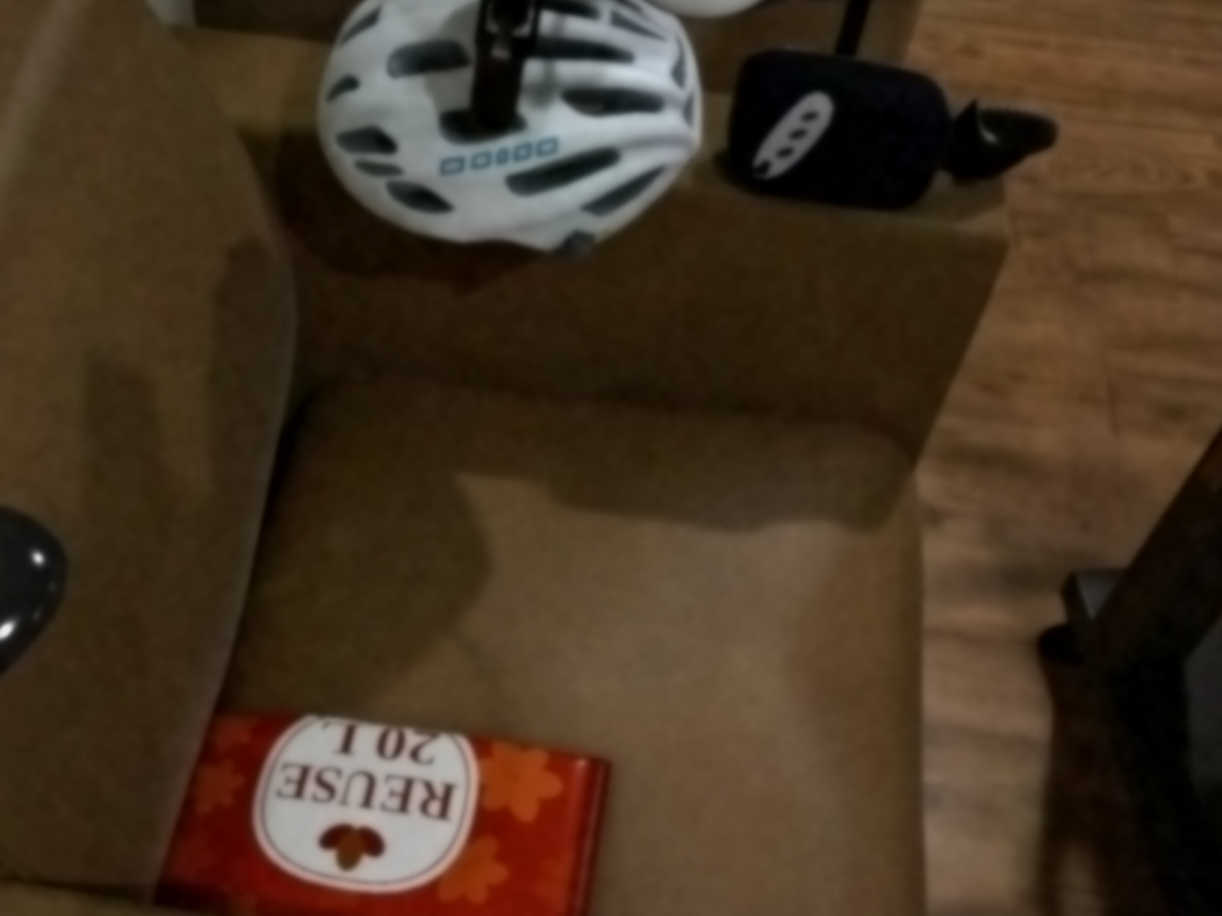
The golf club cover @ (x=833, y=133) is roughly 10 cm across.
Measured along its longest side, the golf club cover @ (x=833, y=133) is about 21 cm.
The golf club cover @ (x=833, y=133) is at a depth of 109 cm.
